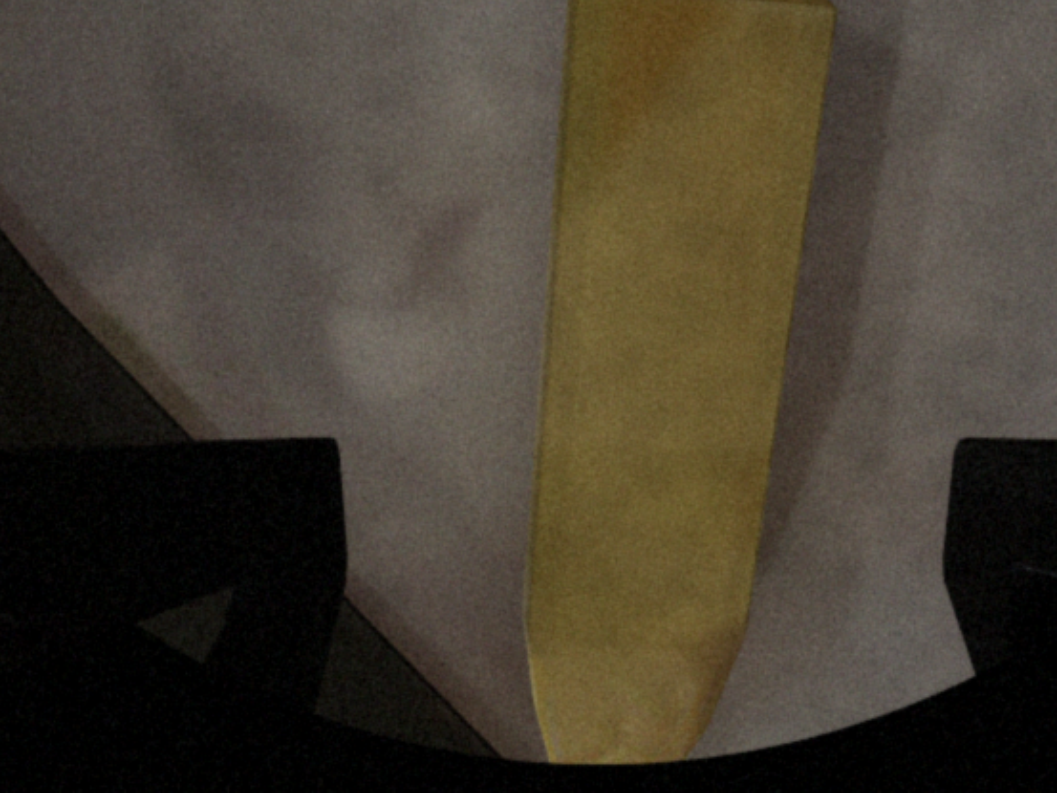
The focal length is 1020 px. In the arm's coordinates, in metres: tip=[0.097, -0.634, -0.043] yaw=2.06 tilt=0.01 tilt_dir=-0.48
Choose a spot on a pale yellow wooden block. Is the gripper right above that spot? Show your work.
Pale yellow wooden block: at (660, 67)
Where the gripper would land: (641, 445)
Error right in the image: about 0.001 m
Error up in the image: about 0.040 m
Image right, in the arm's axes = (cos(yaw), sin(yaw)) = (cos(2.06), sin(2.06)) = (-0.470, 0.883)
Image up, in the arm's axes = (-sin(yaw), cos(yaw)) = (-0.883, -0.470)
Move = error right * image right + error up * image up = 0.001 * (-0.470, 0.883) + 0.040 * (-0.883, -0.470) = (-0.036, -0.018) m
Target = tip + move = (0.097, -0.634) + (-0.036, -0.018) = (0.061, -0.652) m
Distance to move = sqrt((-0.036)^2 + (-0.018)^2) = 0.040 m
Lined up (within 0.02 m)? 0.040 >= 0.02, so no
